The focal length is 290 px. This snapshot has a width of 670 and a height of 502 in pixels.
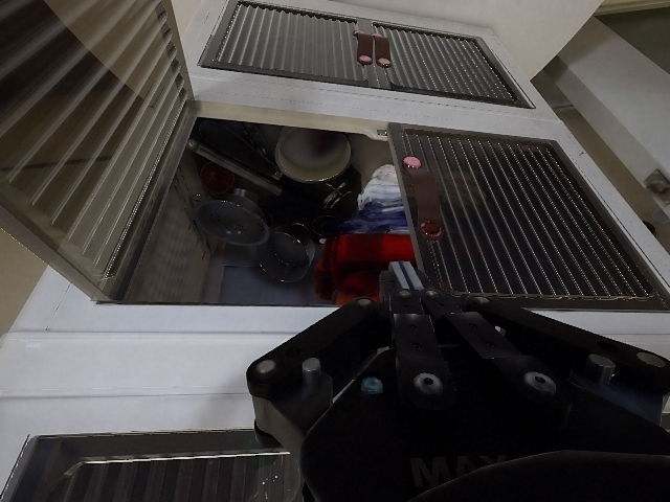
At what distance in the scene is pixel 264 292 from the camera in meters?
0.476

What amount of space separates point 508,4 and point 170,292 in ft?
2.200

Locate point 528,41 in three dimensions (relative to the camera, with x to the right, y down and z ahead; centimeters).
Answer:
(34.7, -37.7, 52.0)

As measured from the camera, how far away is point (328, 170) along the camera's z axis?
0.381 meters

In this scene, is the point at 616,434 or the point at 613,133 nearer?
the point at 616,434

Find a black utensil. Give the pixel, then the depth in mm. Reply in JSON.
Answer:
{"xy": [257, 159], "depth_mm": 337}

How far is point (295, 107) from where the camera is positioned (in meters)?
0.287

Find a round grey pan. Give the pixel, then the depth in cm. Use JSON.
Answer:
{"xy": [284, 265], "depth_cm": 48.0}

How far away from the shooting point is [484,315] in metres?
0.109

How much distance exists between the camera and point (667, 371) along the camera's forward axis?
0.256 feet

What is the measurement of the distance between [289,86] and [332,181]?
0.449 feet

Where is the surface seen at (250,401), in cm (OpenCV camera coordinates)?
(-4.1, 7.4, 14.2)

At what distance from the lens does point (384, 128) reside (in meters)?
0.303

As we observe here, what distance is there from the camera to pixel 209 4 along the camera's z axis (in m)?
0.390

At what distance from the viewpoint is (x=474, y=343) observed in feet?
0.279

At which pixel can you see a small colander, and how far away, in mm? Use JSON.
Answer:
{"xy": [235, 214], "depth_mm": 421}

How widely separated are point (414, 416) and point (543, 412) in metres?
0.028

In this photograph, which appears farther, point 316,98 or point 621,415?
point 316,98

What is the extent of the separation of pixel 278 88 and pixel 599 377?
0.328 metres

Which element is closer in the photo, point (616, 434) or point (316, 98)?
point (616, 434)
